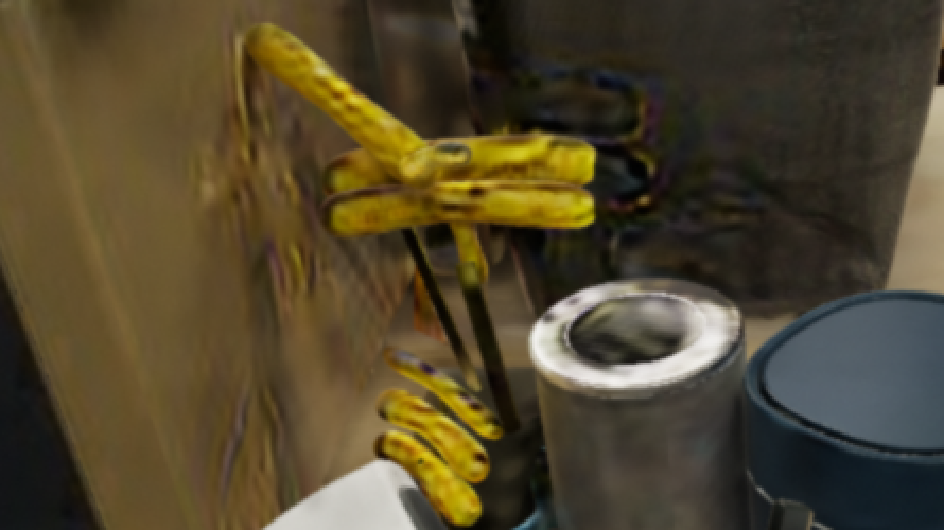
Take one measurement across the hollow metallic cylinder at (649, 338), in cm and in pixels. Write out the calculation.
Actual size: about 9.5 cm
Opposite edges: (528, 338), (744, 338)
Size in pixels = 744 - 528 = 216 px
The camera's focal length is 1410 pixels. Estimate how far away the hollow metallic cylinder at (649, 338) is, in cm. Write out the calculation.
Distance from the camera = focal length * actual size / size in pixels = 1410 * 9.5 / 216 = 62.0 cm
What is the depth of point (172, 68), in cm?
61.8
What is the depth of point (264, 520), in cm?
70.8
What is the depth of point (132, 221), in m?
0.576
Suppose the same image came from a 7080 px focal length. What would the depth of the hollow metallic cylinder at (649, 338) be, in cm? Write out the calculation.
Distance from the camera = focal length * actual size / size in pixels = 7080 * 9.5 / 216 = 311.4 cm
